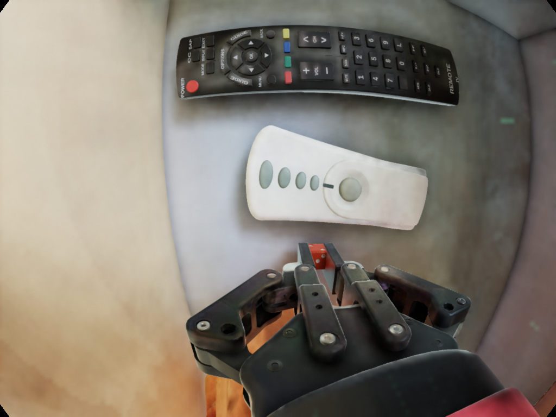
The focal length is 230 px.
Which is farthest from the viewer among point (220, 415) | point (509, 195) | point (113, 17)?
point (509, 195)

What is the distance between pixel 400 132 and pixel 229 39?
14.4 centimetres

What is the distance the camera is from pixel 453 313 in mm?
74

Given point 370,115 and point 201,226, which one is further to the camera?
point 201,226

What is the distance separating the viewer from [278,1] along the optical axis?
0.137 m

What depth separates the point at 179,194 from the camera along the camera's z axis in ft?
0.571

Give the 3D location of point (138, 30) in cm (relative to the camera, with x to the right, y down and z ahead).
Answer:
(-9.3, -11.8, 10.4)

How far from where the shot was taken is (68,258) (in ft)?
0.228

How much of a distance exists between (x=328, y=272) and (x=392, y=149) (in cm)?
10.7

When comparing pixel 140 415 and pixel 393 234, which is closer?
pixel 140 415

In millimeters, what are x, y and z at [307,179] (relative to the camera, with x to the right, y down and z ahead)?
(18, -17, 138)

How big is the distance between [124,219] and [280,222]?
11.2 cm

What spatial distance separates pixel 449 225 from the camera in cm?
18.1

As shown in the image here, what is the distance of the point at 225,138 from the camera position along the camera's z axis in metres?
0.164

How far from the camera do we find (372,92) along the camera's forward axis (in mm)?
132

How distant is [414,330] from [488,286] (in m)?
0.256

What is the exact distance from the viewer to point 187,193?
0.174 m
